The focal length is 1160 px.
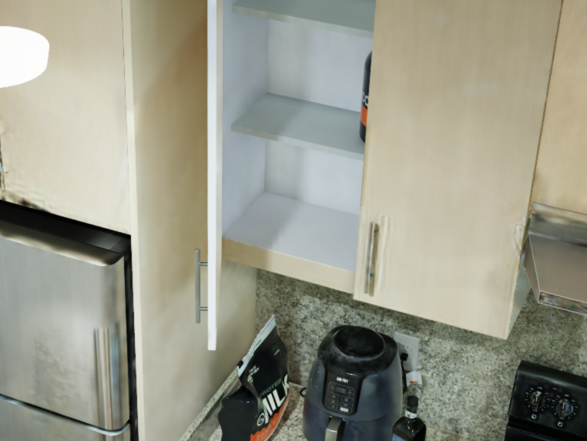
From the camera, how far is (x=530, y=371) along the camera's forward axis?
10.401ft

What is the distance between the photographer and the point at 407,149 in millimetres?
2729

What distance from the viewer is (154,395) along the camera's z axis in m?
2.995

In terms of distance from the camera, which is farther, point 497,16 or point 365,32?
point 365,32

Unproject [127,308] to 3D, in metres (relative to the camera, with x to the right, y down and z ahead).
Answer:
(-0.399, 0.210, 2.795)

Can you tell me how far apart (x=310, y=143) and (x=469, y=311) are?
1.890 ft

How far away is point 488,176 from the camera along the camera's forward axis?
105.45 inches

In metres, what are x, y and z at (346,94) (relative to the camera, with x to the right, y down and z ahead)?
(0.139, -0.332, 3.069)

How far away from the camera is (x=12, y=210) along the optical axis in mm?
2865

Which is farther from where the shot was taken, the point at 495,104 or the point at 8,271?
the point at 8,271

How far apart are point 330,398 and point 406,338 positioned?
30.5 cm

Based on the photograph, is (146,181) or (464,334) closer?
(146,181)

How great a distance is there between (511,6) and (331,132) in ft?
2.166

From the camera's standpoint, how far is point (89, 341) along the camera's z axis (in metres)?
2.791

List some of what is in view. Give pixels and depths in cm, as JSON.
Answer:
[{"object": "whey protein bag", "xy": [263, 403], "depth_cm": 331.8}, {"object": "cabinet door", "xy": [215, 85], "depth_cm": 243.6}, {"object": "air fryer", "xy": [355, 375], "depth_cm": 317.1}, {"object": "dark oil bottle", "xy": [409, 430], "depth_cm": 311.2}]

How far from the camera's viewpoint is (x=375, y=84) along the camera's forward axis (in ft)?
8.800

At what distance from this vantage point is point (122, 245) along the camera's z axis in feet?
9.014

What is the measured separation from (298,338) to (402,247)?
77.0 cm
